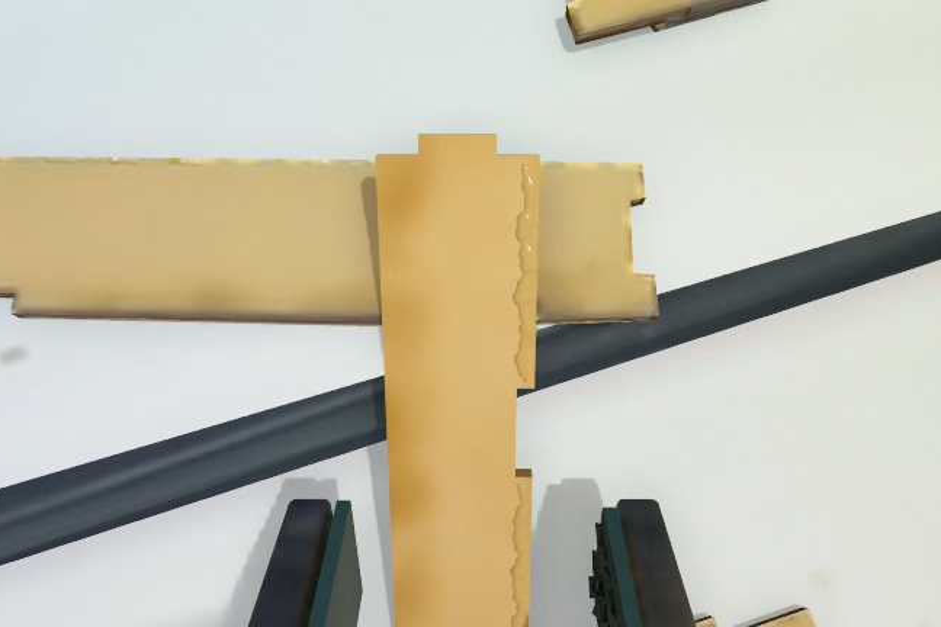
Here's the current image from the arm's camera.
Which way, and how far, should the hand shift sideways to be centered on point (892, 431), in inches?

Right by 2.9 inches

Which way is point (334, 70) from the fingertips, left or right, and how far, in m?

Left by 0.022 metres

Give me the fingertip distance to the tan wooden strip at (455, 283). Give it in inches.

Around 1.6 inches

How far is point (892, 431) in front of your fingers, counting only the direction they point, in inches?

Around 0.9 inches

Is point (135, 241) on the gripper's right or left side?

Left

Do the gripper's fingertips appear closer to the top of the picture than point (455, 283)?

No

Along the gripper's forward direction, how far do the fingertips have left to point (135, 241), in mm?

Around 20 millimetres

